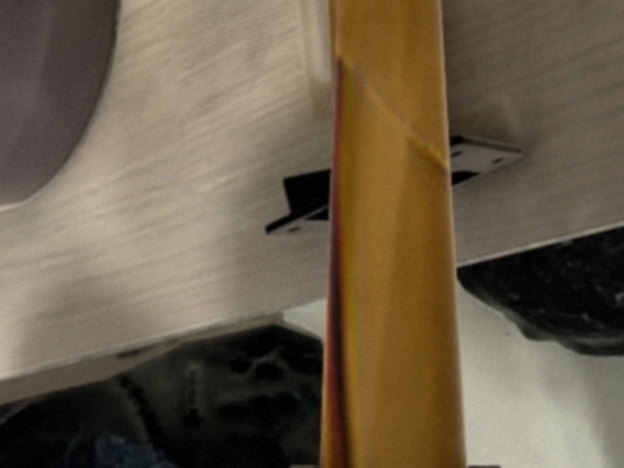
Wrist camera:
**Question:** Give me the range from the camera to the spot at <249, 68>.
(A) 0.34 m
(B) 0.49 m
(C) 0.69 m
**Answer:** A

**Question:** From this vantage point, how far off is the spot at <50, 460>?
(A) 0.59 m
(B) 0.91 m
**Answer:** B

**Question:** Please tell me whether the spot at <136, 13> or the spot at <554, 110> is farther from the camera.
(A) the spot at <554, 110>
(B) the spot at <136, 13>
**Answer:** B

**Question:** I want the one farther from the camera, the spot at <200, 448> or the spot at <349, 398>.
(A) the spot at <349, 398>
(B) the spot at <200, 448>
**Answer:** B

**Question:** How long would a straight line from the spot at <136, 13> to the spot at <200, 448> be?
(A) 1.38 m
(B) 4.67 m
(C) 0.75 m
(D) 2.54 m
**Answer:** C

**Question:** From this vantage point, how far off is the spot at <85, 452>?
(A) 0.52 m
(B) 0.29 m
(C) 0.93 m
(D) 1.66 m
**Answer:** C

